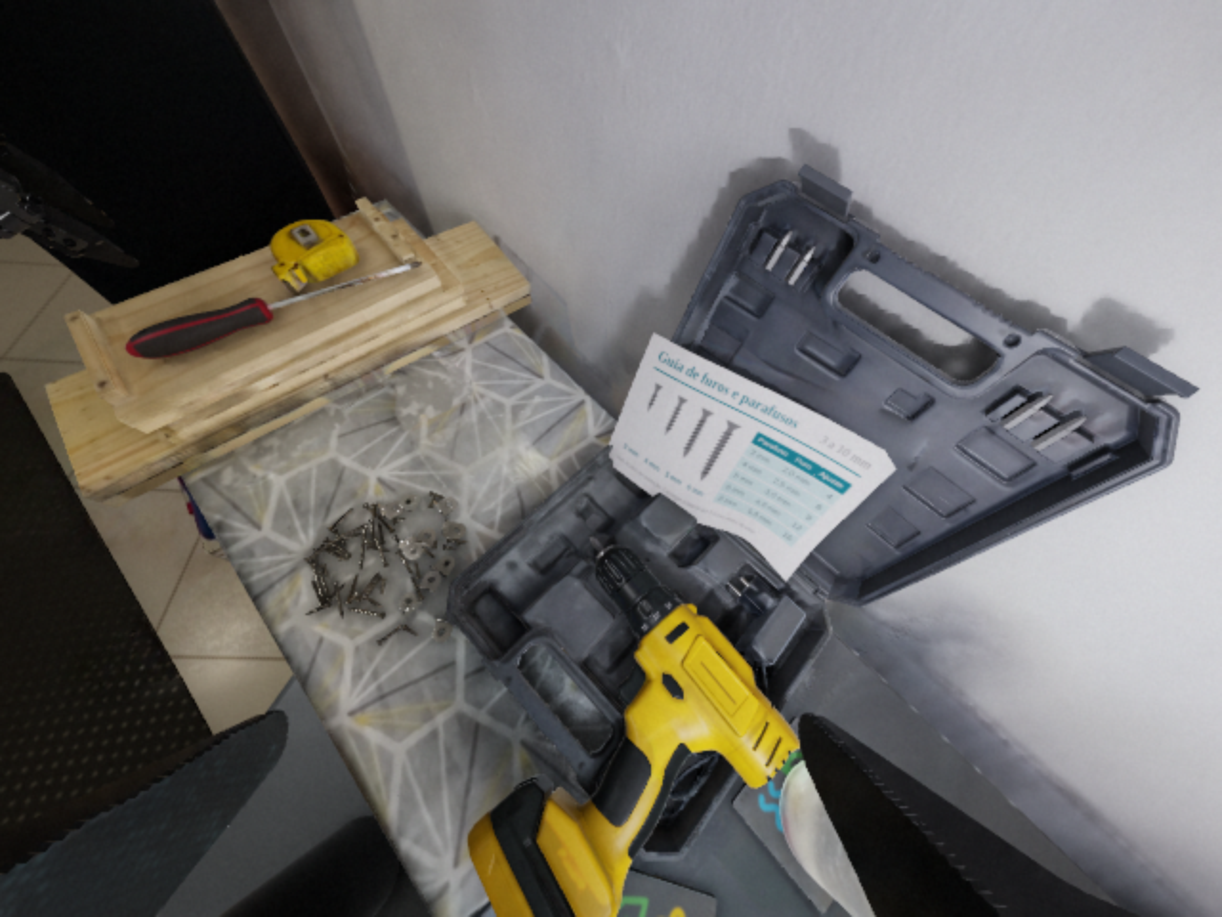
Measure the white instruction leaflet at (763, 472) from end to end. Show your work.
Real size ≈ 20.3 cm
Opposite edges: (629, 391), (842, 519)
Size in pixels = √((842 - 629)² + (519 - 391)²) = 249 px
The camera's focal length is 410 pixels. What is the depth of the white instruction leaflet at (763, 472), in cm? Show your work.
Distance = focal length · real size / size in pixels = 410 · 20.3 / 249 = 33.4 cm
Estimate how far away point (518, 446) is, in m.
0.435
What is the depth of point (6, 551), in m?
1.040
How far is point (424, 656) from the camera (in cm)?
34.6
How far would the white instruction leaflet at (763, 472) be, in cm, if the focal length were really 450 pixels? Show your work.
Distance = focal length · real size / size in pixels = 450 · 20.3 / 249 = 36.7 cm
